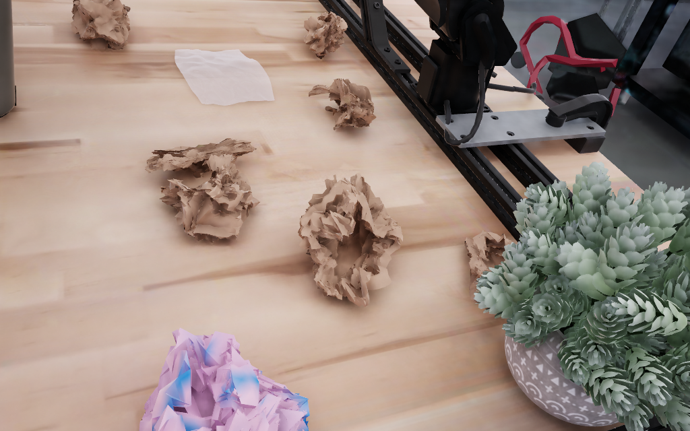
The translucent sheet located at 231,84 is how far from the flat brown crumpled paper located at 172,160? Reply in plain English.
The vector from the flat brown crumpled paper located at 172,160 to the translucent sheet located at 231,84 has a length of 16.9 cm.
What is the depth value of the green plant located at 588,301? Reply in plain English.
The range from the camera to the green plant located at 588,301 is 32.3 cm.
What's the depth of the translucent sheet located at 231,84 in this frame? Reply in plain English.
Seen from the camera, the translucent sheet located at 231,84 lies at a depth of 57.0 cm.
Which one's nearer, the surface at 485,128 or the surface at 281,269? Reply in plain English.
Of the two, the surface at 485,128 and the surface at 281,269, the one nearest the camera is the surface at 281,269.
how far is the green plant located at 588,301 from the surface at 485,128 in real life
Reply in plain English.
The Euclidean distance from the surface at 485,128 to the green plant located at 588,301 measures 26.7 cm.
